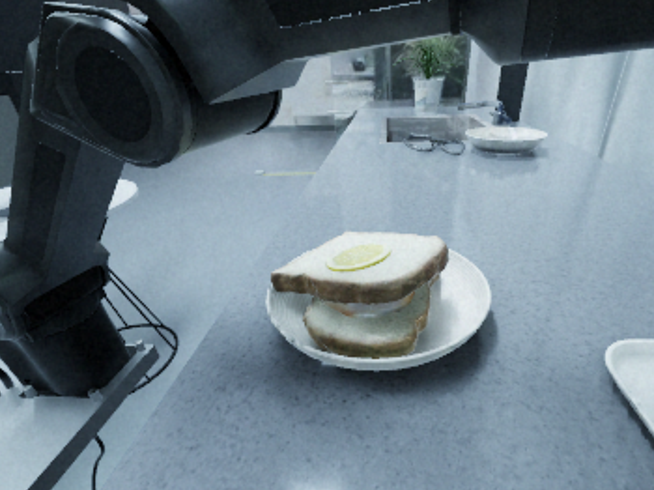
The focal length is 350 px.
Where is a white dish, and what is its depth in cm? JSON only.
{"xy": [511, 146], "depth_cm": 81.6}
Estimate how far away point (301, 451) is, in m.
0.212
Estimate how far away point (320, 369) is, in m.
0.269
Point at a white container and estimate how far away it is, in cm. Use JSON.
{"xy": [423, 96], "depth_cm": 159.6}
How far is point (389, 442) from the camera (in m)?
0.216
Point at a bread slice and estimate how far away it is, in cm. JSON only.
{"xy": [307, 275], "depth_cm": 28.7}
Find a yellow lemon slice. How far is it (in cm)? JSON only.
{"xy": [337, 260], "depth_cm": 29.7}
